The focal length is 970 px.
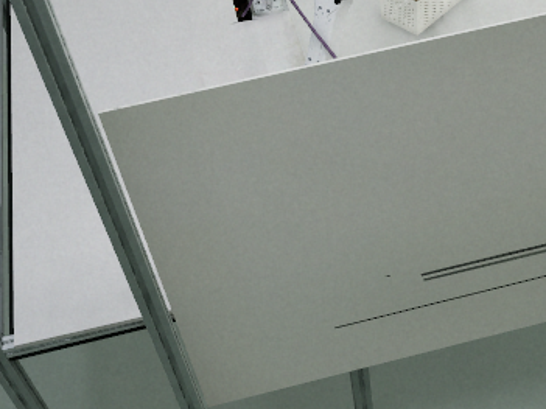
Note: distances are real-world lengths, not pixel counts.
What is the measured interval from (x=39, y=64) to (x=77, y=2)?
1.312 m

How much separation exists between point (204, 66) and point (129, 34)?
0.237 m

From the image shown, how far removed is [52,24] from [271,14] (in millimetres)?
1215

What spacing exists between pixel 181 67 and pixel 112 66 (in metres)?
0.168

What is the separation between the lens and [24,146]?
218.1cm

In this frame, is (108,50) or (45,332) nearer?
(45,332)

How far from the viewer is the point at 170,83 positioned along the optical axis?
88.91 inches

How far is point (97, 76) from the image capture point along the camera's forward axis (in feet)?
7.567

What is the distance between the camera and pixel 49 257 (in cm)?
196.0

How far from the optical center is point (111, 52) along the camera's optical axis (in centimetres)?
236.1

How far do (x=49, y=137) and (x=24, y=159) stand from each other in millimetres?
76

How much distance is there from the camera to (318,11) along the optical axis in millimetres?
1839

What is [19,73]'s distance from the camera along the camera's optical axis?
2.350 m

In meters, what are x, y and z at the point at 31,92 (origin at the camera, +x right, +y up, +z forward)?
(-0.559, 0.261, 2.299)

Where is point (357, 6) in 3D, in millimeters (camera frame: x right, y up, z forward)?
(206, 484, 2362)

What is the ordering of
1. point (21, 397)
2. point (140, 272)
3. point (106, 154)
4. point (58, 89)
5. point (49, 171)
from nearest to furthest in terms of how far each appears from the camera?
point (58, 89) → point (106, 154) → point (140, 272) → point (21, 397) → point (49, 171)

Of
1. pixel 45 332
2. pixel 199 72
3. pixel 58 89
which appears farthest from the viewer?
pixel 199 72

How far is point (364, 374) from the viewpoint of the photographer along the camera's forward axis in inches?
84.87

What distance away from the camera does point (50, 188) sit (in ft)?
6.839

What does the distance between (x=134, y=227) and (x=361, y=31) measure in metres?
0.969

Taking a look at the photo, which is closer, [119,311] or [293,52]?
[119,311]

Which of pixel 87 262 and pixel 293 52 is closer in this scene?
pixel 87 262

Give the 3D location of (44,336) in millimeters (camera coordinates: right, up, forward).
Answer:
(-422, -245, 1834)
